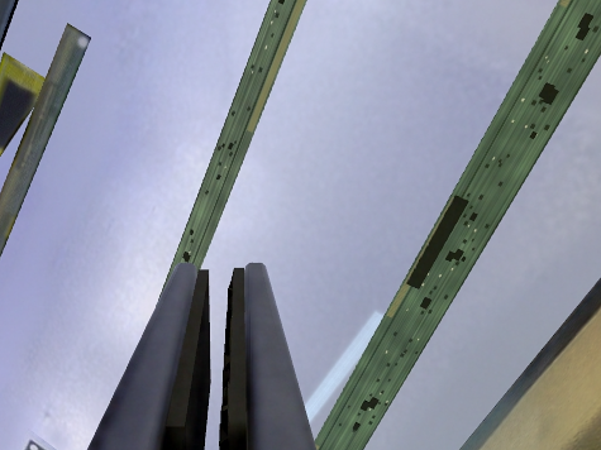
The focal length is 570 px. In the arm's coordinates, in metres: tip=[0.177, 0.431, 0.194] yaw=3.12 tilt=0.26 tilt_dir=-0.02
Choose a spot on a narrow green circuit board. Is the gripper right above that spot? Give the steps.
Narrow green circuit board: pixel (270, 51)
Going straight down, the gripper lands at: (309, 193)
Error right in the picture ≈ -0.016 m
Error up in the picture ≈ 0.053 m
Picture right, in the arm's axes = (cos(yaw), sin(yaw)) = (cos(3.12), sin(3.12)) = (-1.000, 0.022)
Picture up, in the arm's axes = (-sin(yaw), cos(yaw)) = (-0.022, -1.000)
Move = error right · picture right + error up · picture up = -0.016 · (-1.000, 0.022) + 0.053 · (-0.022, -1.000) = (0.015, -0.053) m
Target = tip + move = (0.177, 0.431) + (0.015, -0.053) = (0.192, 0.378) m
Length of the move = √(0.015² + (-0.053)²) = 0.055 m
Lined up (within 0.02 m)? 0.055 ≥ 0.02, so no
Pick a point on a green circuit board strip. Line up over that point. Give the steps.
Green circuit board strip: pixel (495, 180)
Going straight down, the gripper lands at: (309, 193)
Error right in the picture ≈ 0.065 m
Error up in the picture ≈ 0.009 m
Picture right, in the arm's axes = (cos(yaw), sin(yaw)) = (cos(3.12), sin(3.12)) = (-1.000, 0.022)
Picture up, in the arm's axes = (-sin(yaw), cos(yaw)) = (-0.022, -1.000)
Move = error right · picture right + error up · picture up = 0.065 · (-1.000, 0.022) + 0.009 · (-0.022, -1.000) = (-0.065, -0.008) m
Target = tip + move = (0.177, 0.431) + (-0.065, -0.008) = (0.112, 0.423) m
Length of the move = √((-0.065)² + (-0.008)²) = 0.065 m
Lined up before the move (within 0.02 m)? 0.065 ≥ 0.02, so no
